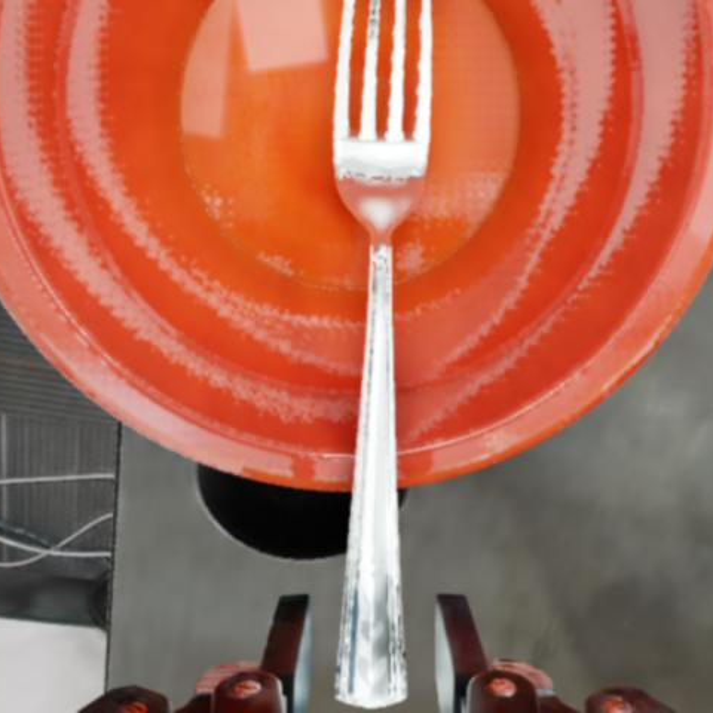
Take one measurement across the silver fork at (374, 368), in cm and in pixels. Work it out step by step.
Actual size ≈ 14.5 cm
Edges: (365, 706), (381, 136)
Size in the image = sqrt((381 - 365)^2 + (706 - 136)^2) = 570 px
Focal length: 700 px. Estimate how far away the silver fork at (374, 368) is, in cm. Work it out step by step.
Distance = focal length * actual size / size in the image = 700 * 14.5 / 570 = 17.8 cm
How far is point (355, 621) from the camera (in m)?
0.172
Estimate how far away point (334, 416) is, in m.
0.187
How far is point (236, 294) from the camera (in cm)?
19.9
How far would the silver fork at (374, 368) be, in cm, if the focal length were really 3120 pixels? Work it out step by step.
Distance = focal length * actual size / size in the image = 3120 * 14.5 / 570 = 79.4 cm
